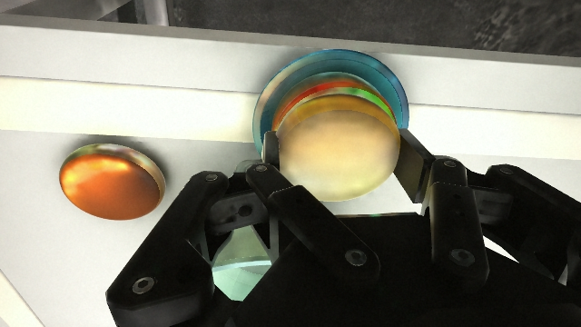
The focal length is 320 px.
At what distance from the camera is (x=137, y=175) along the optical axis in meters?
0.212

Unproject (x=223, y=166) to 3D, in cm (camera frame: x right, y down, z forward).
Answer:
(-4.8, 0.2, 23.1)

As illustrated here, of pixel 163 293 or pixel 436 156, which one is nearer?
pixel 163 293

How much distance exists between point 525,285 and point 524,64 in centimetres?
17.1

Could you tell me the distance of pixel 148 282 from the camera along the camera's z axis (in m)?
0.074

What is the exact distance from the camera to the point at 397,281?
78 mm

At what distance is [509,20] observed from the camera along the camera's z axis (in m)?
0.945

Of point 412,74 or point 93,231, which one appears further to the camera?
point 93,231

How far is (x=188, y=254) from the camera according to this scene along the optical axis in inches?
3.21

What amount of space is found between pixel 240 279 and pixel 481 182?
232mm

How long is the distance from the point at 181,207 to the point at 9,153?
19.3 centimetres

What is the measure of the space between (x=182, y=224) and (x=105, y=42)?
13.6 cm

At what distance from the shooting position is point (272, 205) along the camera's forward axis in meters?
0.100

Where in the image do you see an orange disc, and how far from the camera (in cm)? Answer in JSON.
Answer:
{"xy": [102, 191], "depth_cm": 21.9}

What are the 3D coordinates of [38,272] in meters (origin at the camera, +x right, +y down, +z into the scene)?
(-0.232, 0.101, 0.295)

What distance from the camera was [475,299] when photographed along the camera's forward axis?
0.073 m

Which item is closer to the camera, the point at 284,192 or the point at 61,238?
the point at 284,192

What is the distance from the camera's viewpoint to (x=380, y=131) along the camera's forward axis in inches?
5.77
